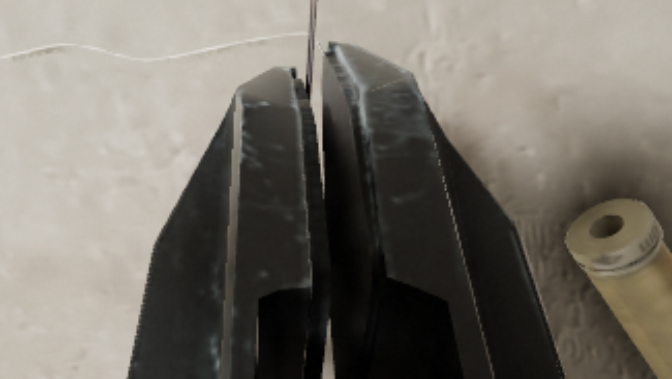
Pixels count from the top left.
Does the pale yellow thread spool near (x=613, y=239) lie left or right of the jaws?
right

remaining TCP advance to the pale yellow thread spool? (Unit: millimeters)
18

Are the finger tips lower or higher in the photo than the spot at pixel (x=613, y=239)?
higher

